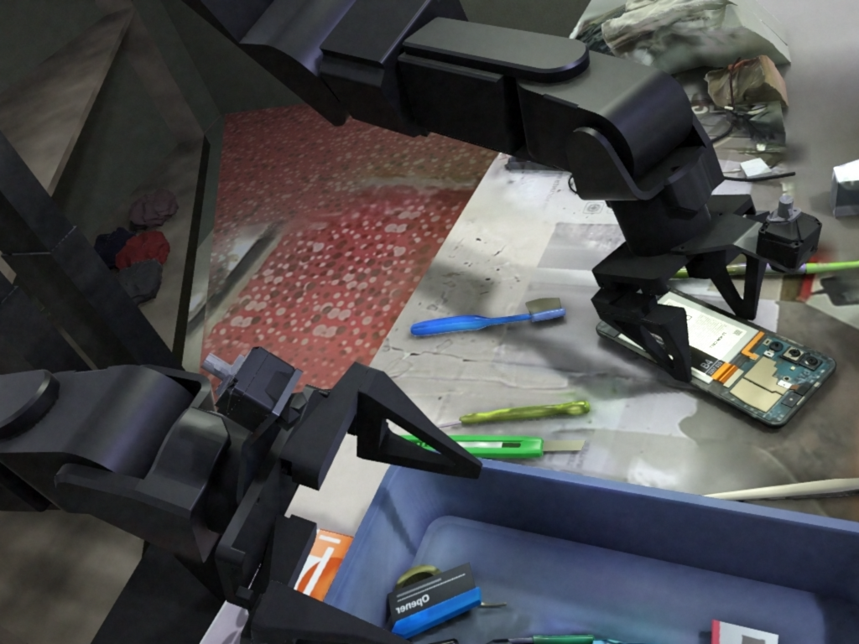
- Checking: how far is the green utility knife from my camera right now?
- Roughly 53cm from the viewpoint.
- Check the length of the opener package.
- My estimate is 6cm.
